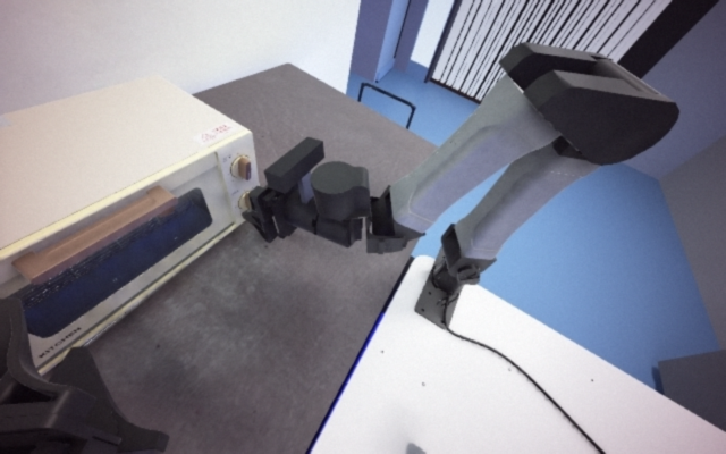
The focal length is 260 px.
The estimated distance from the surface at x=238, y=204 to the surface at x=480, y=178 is 0.382 m.
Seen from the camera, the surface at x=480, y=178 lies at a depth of 0.287 m.
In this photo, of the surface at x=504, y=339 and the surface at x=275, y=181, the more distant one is the surface at x=504, y=339.
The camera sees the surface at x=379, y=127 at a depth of 0.841 m.
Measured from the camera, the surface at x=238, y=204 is 0.452 m away.
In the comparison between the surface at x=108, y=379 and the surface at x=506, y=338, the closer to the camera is the surface at x=108, y=379.
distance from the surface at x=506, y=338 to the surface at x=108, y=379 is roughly 0.623 m
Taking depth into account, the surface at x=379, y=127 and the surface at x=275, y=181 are 0.616 m apart.
